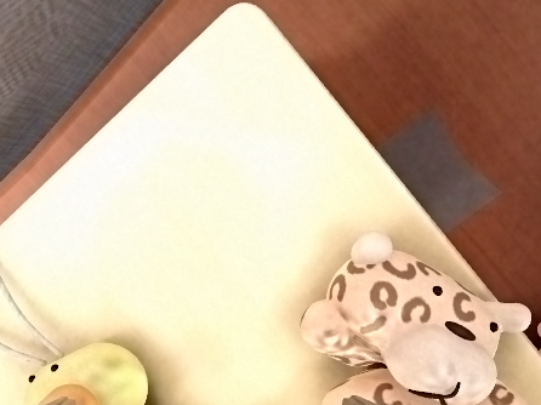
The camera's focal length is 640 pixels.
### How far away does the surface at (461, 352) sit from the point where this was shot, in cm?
14.6 cm

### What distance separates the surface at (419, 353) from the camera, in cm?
14.4 cm

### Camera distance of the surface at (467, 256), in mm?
271 mm

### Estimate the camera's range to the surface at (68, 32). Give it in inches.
12.3 in

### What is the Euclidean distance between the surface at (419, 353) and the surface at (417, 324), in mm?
7 mm

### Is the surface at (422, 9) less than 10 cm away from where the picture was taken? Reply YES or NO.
NO

